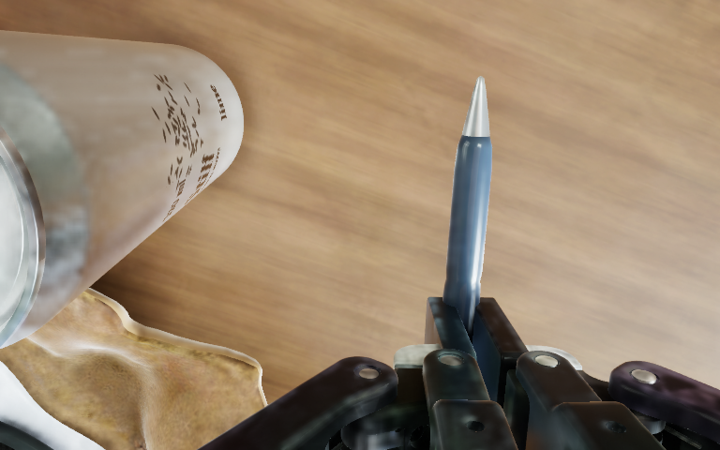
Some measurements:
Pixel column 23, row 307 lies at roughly 85 mm from the camera.
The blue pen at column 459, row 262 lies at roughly 155 mm from the camera.
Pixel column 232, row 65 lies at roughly 225 mm from the camera.
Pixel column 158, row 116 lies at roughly 132 mm from the camera.
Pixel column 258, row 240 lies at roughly 245 mm from the camera.
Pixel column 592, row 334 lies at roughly 258 mm from the camera.
